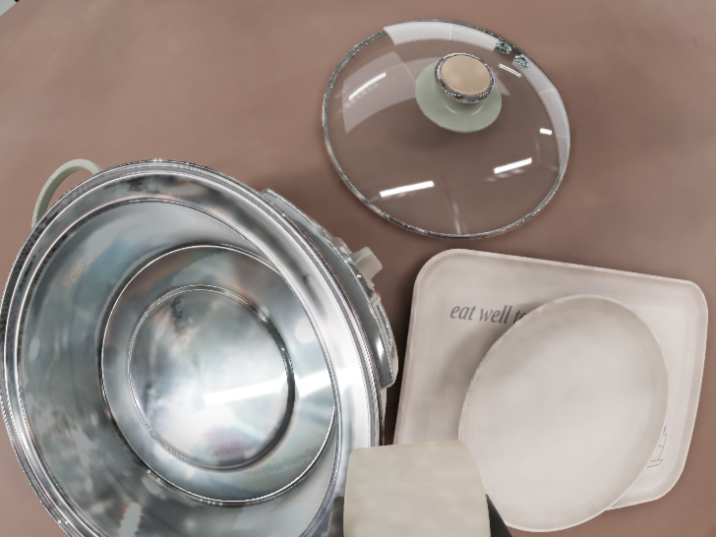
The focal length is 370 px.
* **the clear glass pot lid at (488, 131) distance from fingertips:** 26.0 centimetres
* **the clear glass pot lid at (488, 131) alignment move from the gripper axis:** Right: 8.0 centimetres / up: 19.9 centimetres
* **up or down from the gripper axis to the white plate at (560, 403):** Down
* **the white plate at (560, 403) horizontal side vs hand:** Right
